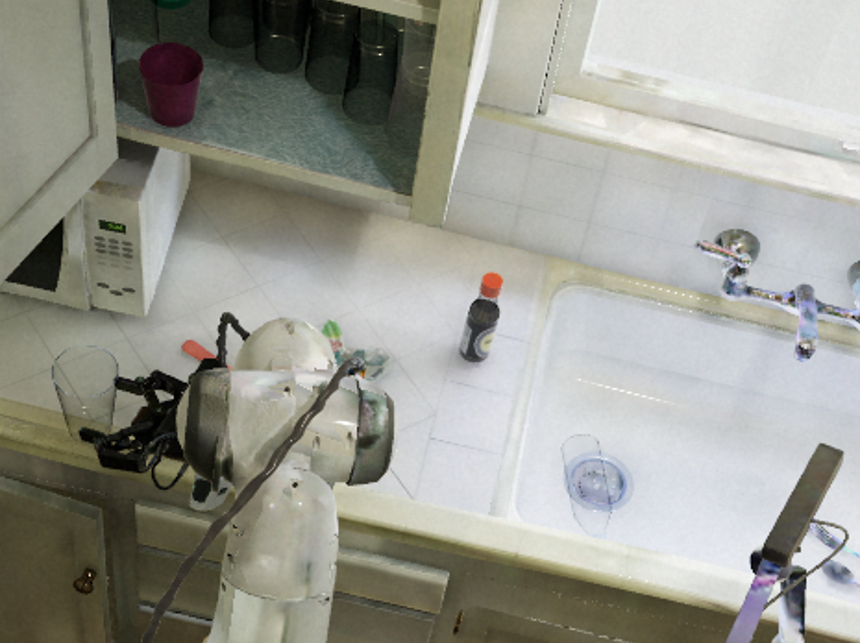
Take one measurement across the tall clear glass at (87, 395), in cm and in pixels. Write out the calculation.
Physical span ≈ 7.5 cm
Endpoints: (57, 395), (116, 395)
Span in pixels = 116 - 57 = 59 px
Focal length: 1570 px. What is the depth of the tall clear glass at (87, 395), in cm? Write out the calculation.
Depth = focal length * physical span / span in pixels = 1570 * 7.5 / 59 = 199.6 cm
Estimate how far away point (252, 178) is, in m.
2.463
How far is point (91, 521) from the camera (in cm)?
222.4
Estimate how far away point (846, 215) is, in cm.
227.8
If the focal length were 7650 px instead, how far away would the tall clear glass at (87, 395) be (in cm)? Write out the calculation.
Depth = focal length * physical span / span in pixels = 7650 * 7.5 / 59 = 972.5 cm
